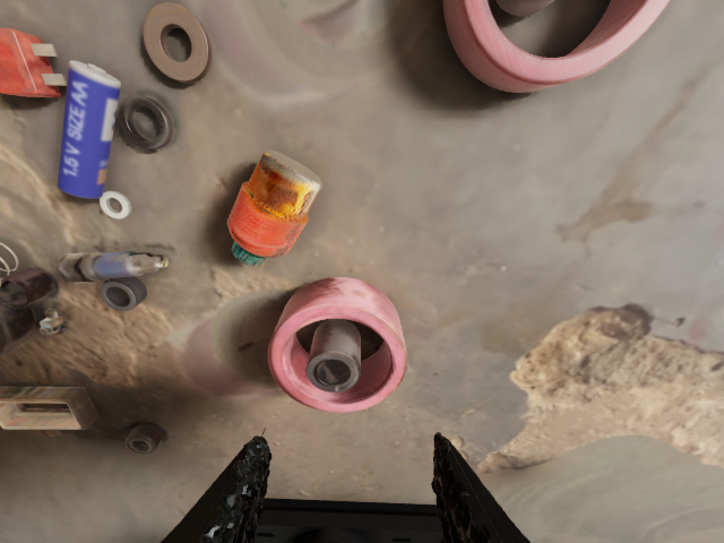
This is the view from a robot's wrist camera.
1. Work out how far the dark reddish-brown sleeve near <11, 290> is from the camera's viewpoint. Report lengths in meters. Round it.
0.15 metres
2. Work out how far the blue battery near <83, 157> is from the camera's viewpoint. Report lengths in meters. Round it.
0.12 metres
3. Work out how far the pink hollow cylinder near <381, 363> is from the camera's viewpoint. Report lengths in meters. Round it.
0.16 metres
